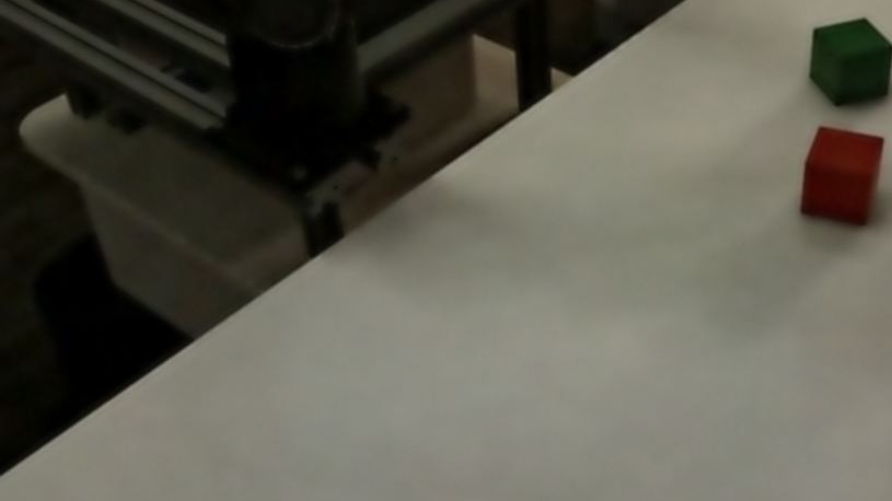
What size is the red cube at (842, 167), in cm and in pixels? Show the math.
True span ≈ 6.8 cm
Endpoints: (833, 219), (849, 131)
Apparent span = sqrt((849 - 833)^2 + (219 - 131)^2) = 89 px
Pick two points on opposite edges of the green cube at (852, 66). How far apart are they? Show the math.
True span ≈ 6.9 cm
Endpoints: (843, 22), (860, 101)
Apparent span = sqrt((860 - 843)^2 + (101 - 22)^2) = 81 px
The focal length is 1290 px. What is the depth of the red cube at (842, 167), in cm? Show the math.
Depth = focal length * true span / apparent span = 1290 * 6.8 / 89 = 98.6 cm
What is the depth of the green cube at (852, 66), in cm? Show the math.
Depth = focal length * true span / apparent span = 1290 * 6.9 / 81 = 109.9 cm
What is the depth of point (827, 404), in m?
0.829
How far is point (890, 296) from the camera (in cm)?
90.4
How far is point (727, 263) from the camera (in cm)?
93.7
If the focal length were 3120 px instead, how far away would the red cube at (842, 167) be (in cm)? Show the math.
Depth = focal length * true span / apparent span = 3120 * 6.8 / 89 = 238.4 cm
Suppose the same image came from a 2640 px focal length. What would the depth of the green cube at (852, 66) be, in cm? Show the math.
Depth = focal length * true span / apparent span = 2640 * 6.9 / 81 = 224.9 cm
